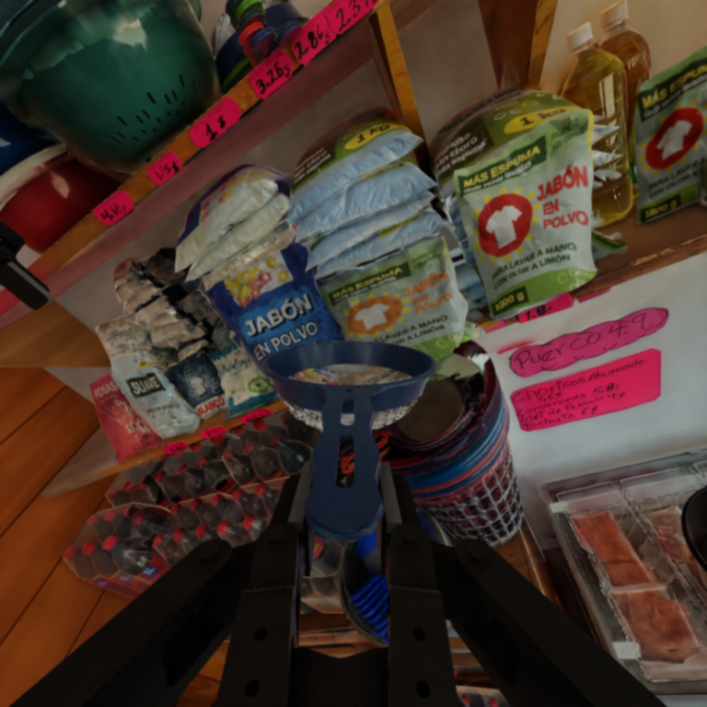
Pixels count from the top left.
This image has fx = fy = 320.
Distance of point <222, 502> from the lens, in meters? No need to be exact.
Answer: Close to 0.76 meters.
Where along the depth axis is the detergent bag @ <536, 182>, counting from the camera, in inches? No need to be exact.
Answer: Estimated at 13 inches.
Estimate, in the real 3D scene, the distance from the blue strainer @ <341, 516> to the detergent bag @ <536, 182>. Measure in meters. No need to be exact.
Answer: Estimated: 0.38 meters.
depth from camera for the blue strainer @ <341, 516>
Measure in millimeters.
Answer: Depth: 98 millimeters.
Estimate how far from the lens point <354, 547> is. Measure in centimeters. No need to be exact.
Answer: Around 75 centimeters.
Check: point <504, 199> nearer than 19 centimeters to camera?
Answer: No.
